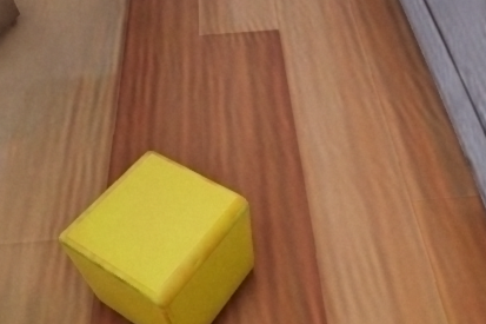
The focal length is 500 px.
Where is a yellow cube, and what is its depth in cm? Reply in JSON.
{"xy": [194, 227], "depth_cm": 10.1}
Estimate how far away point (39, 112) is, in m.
0.165
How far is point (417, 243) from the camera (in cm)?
13.2
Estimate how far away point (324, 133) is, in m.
0.156
